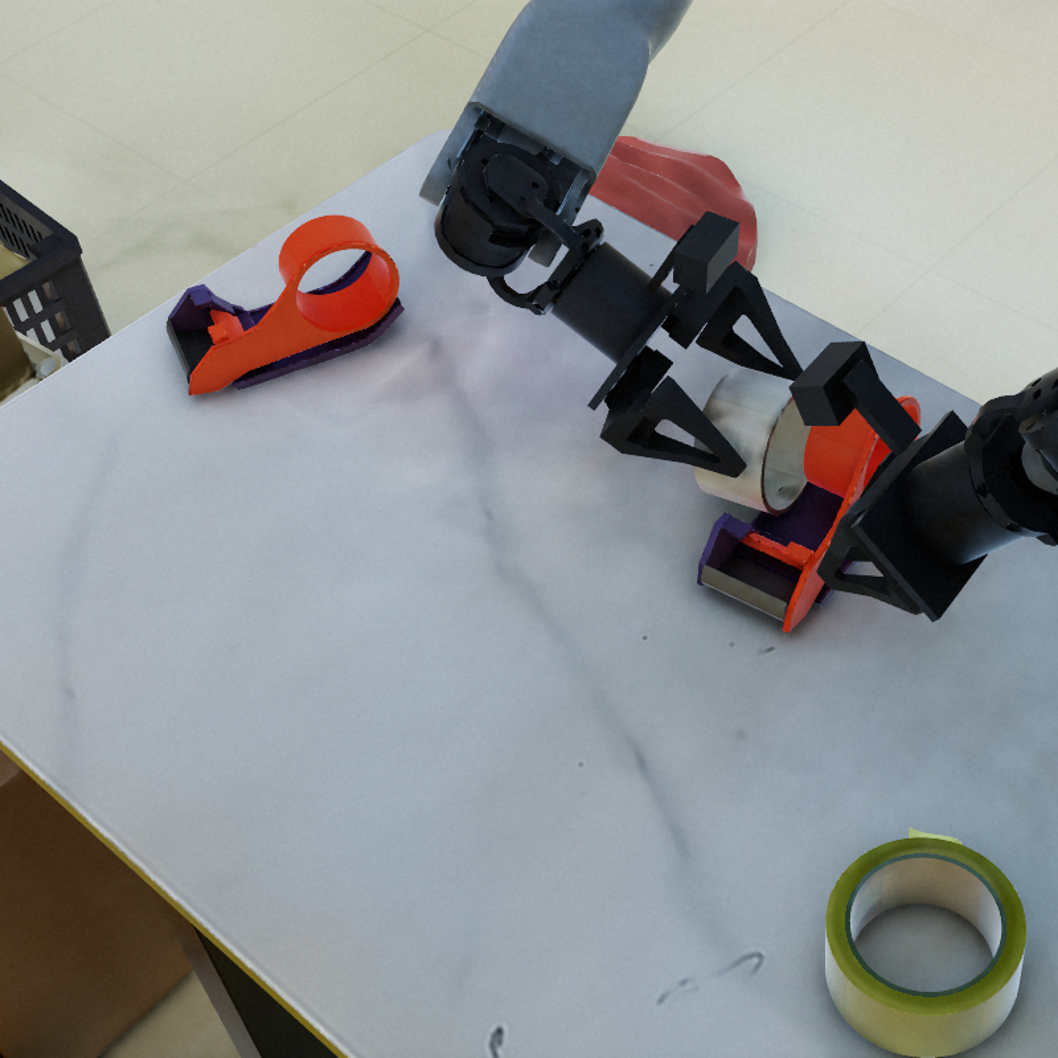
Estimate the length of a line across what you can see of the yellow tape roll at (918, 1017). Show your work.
Actual size ≈ 10.0 cm
Opposite edges: (825, 928), (1022, 960)
Size in the image = sqrt((1022 - 825)^2 + (960 - 928)^2) = 200 px
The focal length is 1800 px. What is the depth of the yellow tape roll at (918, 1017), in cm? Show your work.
Distance from the camera = focal length * actual size / size in the image = 1800 * 10.0 / 200 = 90.0 cm
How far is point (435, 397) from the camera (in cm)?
126.3
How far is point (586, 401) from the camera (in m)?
1.254
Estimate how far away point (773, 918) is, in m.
0.977
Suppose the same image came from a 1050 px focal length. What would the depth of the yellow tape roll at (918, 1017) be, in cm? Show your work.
Distance from the camera = focal length * actual size / size in the image = 1050 * 10.0 / 200 = 52.5 cm
